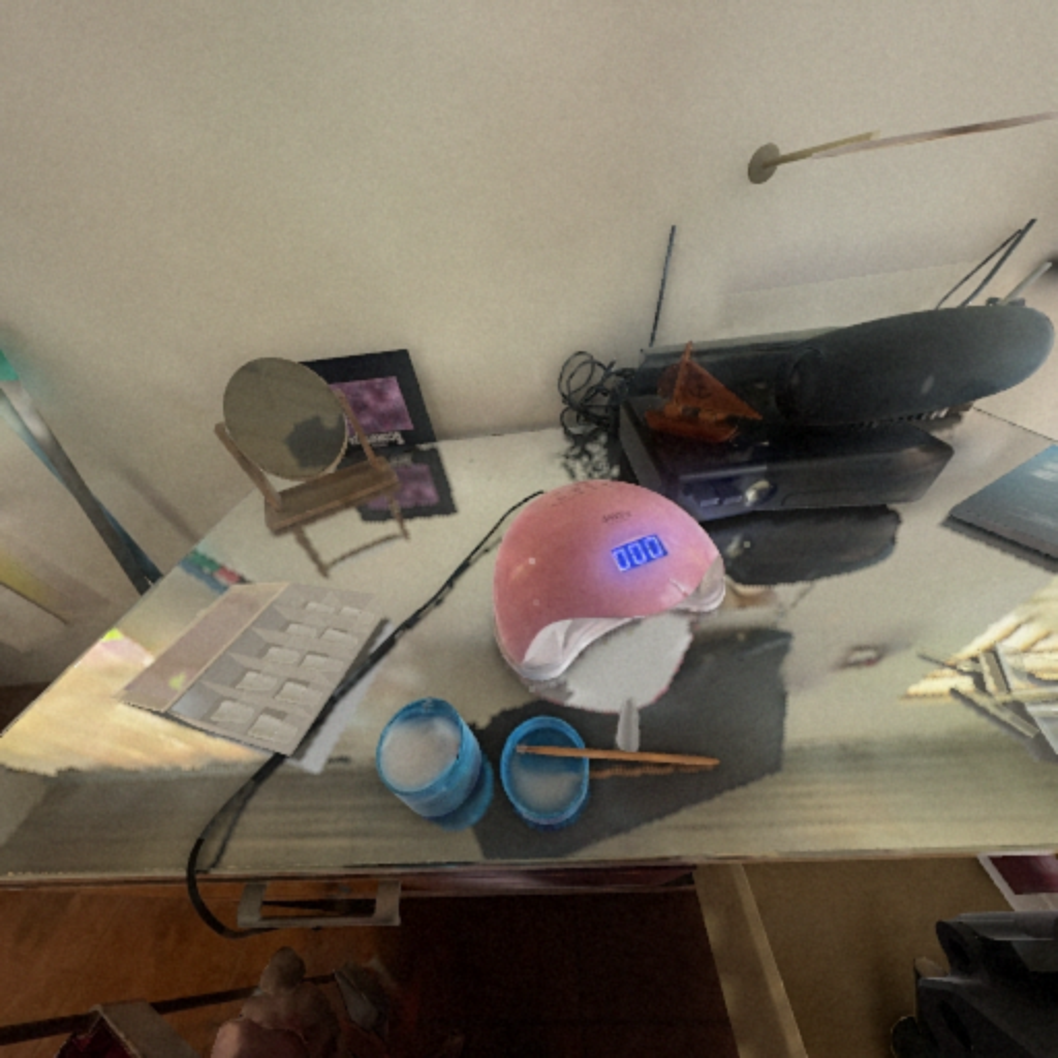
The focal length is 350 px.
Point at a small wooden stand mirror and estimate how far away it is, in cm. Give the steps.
Pixel: (306, 418)
Edge pixels: (242, 467), (349, 407)
Size in the image = sqrt((349 - 242)**2 + (467 - 407)**2) = 123 px
Real size ~ 16.0 cm
Depth = focal length * real size / size in the image = 350 * 16.0 / 123 = 45.5 cm
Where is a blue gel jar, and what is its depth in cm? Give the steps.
Pixel: (420, 761)
Edge pixels: (390, 717), (469, 795)
Size in the image = sqrt((469 - 390)**2 + (795 - 717)**2) = 111 px
Real size ~ 7.3 cm
Depth = focal length * real size / size in the image = 350 * 7.3 / 111 = 23.0 cm
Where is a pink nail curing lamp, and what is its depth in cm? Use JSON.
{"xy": [554, 569], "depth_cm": 26.3}
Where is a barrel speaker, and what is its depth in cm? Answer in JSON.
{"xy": [831, 385], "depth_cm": 33.1}
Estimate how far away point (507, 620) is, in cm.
29.0
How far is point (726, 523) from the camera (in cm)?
40.9
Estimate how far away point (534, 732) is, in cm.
26.1
